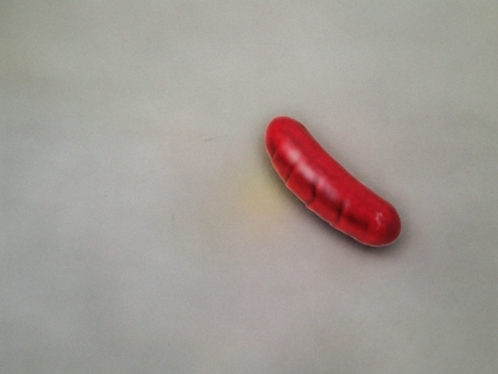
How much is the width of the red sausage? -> 0.029 meters.
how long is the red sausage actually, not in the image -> 0.092 meters.
